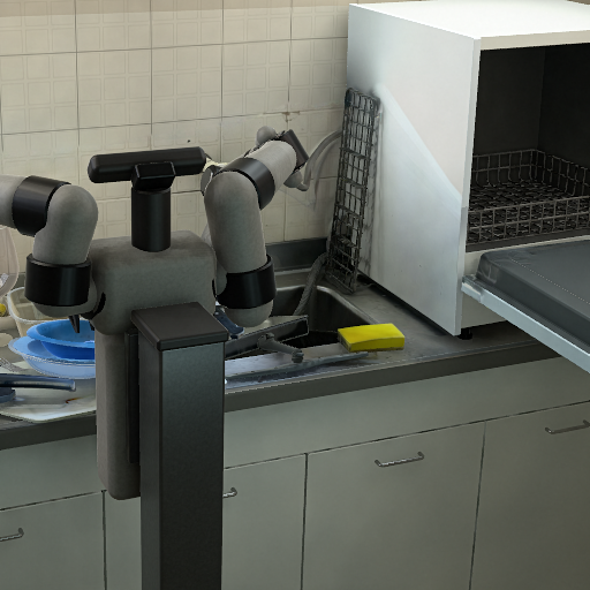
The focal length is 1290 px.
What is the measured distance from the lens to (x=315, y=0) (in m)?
2.808

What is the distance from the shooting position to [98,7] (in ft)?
8.584

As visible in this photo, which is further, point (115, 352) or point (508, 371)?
point (508, 371)

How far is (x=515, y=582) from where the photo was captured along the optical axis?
2.910 metres

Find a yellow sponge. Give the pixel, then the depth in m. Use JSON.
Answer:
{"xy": [375, 340], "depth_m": 2.554}

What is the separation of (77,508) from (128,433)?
0.440m

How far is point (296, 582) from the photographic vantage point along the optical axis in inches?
104.19

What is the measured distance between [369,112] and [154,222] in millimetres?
951

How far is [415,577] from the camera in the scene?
2.778 metres

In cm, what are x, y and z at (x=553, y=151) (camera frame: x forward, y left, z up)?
(302.1, -60.4, 33.5)

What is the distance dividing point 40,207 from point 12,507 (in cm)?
70.0

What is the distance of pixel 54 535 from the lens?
237.1 cm

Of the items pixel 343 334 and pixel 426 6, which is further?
pixel 426 6

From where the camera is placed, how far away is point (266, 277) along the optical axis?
2.017 m

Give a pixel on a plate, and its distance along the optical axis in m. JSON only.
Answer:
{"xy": [37, 365], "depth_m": 2.312}

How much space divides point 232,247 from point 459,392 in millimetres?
846

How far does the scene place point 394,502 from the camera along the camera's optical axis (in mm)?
2683

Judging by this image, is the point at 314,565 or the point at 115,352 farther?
the point at 314,565

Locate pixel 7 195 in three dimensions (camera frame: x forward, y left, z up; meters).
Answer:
(1.886, 0.419, 0.145)

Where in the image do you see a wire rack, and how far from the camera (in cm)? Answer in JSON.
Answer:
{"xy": [372, 113], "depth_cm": 273.6}
